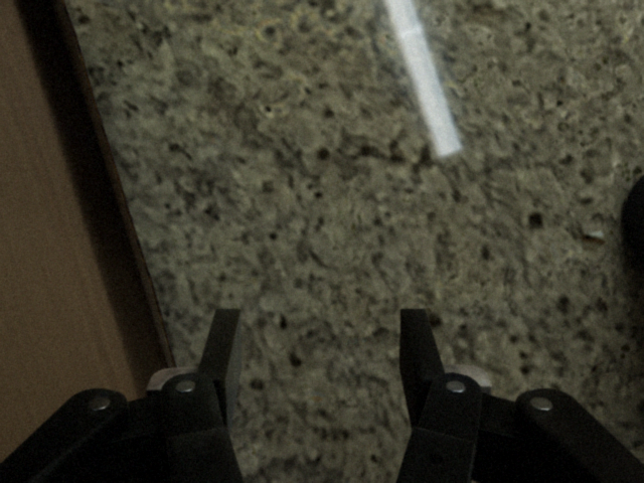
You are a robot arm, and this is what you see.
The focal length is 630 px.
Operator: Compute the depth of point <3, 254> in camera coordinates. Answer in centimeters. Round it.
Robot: 33cm
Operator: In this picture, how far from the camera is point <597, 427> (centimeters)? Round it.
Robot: 13cm
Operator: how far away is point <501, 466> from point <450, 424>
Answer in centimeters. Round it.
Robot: 2cm
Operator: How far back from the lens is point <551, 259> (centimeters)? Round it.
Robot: 39cm
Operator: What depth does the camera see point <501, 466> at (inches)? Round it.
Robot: 6in
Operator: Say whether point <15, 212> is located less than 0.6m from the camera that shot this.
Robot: yes
